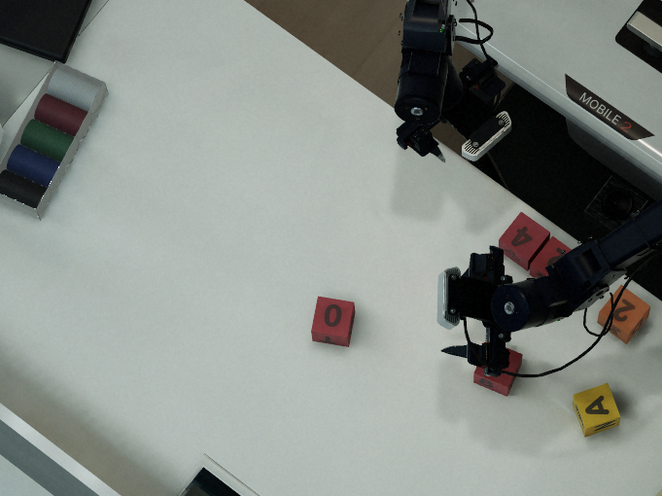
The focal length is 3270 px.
> How far does the camera sit from the red letter block near 328,320 (cm)?
434 cm.
> Distance of the spot at pixel 566,478 from the lens (cm)?
431 cm.
> Tell me the distance from the viewpoint to the spot at pixel 175,305. I need it in cm.
440 cm.
> Could you estimate how far the spot at pixel 428,256 is from the camera (cm)?
441 cm.
> What is the depth value of the spot at pixel 351,428 (cm)?
434 cm.
